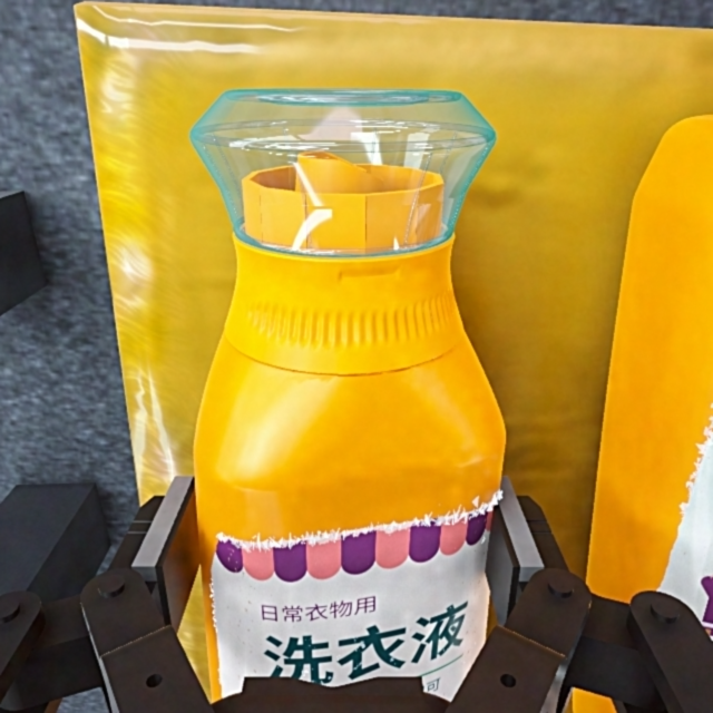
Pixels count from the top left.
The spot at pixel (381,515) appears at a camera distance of thirteen centimetres.
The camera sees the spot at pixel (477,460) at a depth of thirteen centimetres.
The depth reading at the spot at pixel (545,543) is fourteen centimetres.
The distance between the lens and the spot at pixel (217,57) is sixteen centimetres.
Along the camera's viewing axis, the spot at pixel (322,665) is fifteen centimetres out.
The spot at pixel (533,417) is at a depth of twenty centimetres.
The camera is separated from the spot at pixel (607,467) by seventeen centimetres.
